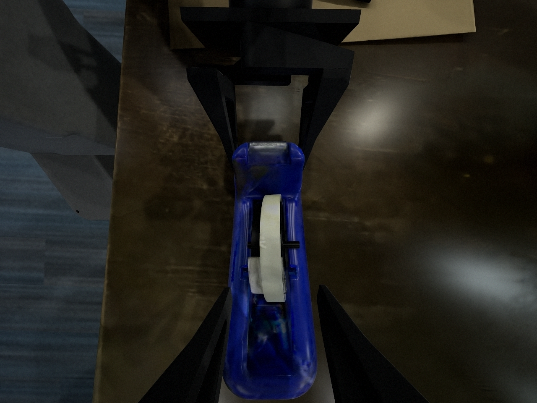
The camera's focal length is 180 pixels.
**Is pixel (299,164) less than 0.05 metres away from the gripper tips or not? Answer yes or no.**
no

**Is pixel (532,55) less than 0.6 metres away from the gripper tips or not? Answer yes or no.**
yes

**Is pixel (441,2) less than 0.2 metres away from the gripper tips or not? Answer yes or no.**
no

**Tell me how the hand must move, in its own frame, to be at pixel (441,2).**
right by 0.213 metres, up by 0.202 metres, forward by 0.254 metres

